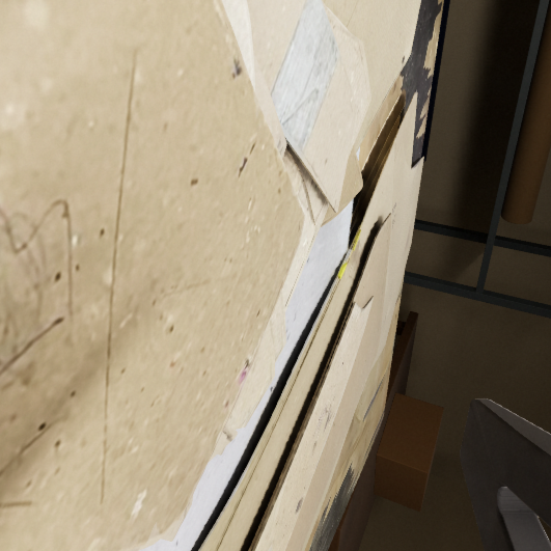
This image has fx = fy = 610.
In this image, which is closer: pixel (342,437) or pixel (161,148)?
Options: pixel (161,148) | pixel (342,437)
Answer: pixel (161,148)
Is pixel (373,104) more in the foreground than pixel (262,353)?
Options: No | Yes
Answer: No
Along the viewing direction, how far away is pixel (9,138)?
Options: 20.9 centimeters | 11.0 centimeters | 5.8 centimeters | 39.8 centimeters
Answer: 11.0 centimeters
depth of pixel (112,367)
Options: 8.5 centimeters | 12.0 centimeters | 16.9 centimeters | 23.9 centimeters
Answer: 16.9 centimeters
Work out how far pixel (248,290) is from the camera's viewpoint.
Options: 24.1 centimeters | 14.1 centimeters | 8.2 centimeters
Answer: 24.1 centimeters
